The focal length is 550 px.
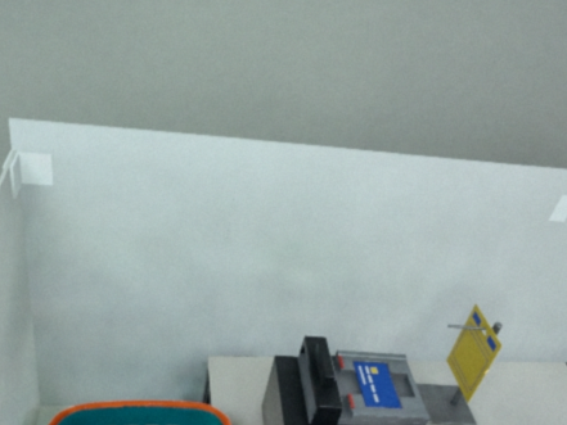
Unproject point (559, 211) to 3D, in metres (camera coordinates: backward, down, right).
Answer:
(-0.972, 0.000, 0.464)

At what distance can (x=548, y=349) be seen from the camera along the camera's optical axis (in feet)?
3.876

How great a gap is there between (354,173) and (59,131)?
430 mm

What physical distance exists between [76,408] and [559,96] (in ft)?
5.640

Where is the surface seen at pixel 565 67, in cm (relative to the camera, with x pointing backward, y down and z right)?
(-180.5, -44.2, 86.1)

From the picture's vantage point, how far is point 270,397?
34.63 inches

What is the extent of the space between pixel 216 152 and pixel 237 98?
89.7cm

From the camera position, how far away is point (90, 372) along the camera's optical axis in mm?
997

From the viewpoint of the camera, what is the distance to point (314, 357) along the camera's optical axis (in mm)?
830

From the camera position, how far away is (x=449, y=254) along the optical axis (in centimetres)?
98.4

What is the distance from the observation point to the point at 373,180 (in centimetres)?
87.3

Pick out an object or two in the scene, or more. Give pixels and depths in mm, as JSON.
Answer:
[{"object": "yellow card", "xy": [480, 356], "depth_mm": 939}, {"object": "teal basket", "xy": [163, 415], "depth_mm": 863}, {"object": "imprinter", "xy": [328, 381], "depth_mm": 778}]

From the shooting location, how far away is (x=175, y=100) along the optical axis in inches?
64.17

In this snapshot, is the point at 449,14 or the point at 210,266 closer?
the point at 210,266

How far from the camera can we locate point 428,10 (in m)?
1.628

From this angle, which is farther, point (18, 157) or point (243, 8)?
point (243, 8)

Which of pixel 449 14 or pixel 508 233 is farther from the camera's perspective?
pixel 449 14

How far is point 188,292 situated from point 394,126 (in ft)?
3.582
